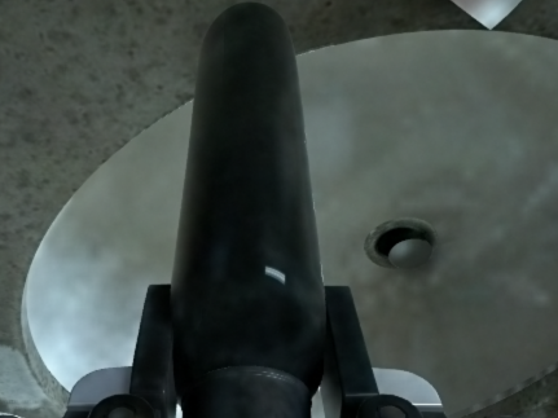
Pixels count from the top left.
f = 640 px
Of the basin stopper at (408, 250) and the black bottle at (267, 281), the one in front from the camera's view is the black bottle.
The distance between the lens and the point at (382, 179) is 20.0 inches.
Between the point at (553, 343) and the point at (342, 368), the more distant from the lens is the point at (553, 343).
